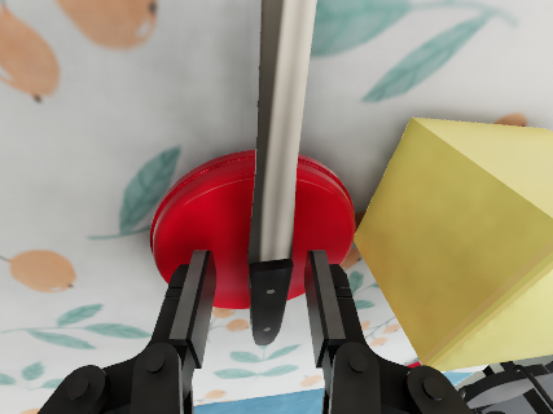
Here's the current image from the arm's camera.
Measured in 3D, the distance from the silver ladle located at <270, 215> to the yellow cube located at <527, 219> is 0.070 m.
Of the two, the yellow cube located at <527, 219> and the surface at <1, 307>, the one nearest the camera is the yellow cube located at <527, 219>.
The estimated depth of the silver ladle located at <270, 215> from the camera is 0.096 m.
The distance from the surface at <87, 154> to the surface at <1, 307> is 0.106 m.
Out of the surface at <135, 246> and the surface at <87, 154>, the one further from the camera is the surface at <135, 246>.
The z-distance from the camera to the surface at <192, 132> is 0.102 m.
The camera sees the surface at <403, 96> at a depth of 0.112 m.
